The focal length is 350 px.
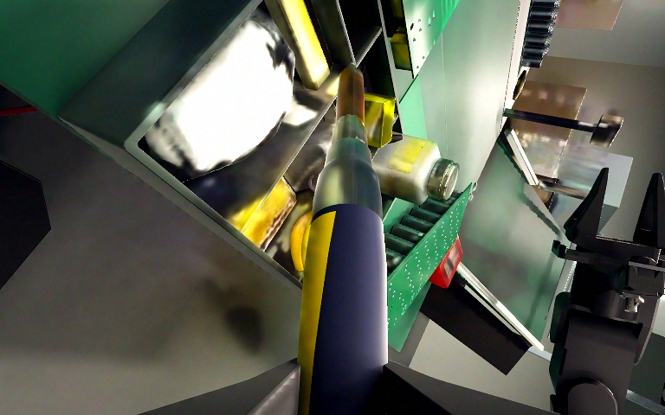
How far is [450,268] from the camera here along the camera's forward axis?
1.07 m

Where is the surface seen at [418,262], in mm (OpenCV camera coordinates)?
(155, 99, 625)

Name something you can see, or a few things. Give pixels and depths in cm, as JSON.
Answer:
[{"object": "yellow bar", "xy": [318, 61], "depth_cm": 24.3}]

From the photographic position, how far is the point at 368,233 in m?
0.10

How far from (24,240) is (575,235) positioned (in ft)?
2.57

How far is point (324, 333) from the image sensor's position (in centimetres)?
8.0

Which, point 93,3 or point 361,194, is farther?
point 93,3

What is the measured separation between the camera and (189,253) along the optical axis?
118.9cm

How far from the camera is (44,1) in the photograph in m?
0.15

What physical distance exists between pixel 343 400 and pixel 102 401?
137.9cm

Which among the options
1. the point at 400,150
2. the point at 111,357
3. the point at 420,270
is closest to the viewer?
the point at 400,150

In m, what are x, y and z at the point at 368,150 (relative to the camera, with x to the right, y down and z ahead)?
(0.013, -0.021, 0.128)

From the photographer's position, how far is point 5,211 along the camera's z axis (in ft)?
1.75

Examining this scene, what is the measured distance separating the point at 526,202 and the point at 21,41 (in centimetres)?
170.0

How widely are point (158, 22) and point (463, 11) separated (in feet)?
1.89

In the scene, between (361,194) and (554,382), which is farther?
(554,382)

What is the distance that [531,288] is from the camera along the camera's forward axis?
5.205ft

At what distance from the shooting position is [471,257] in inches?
52.03
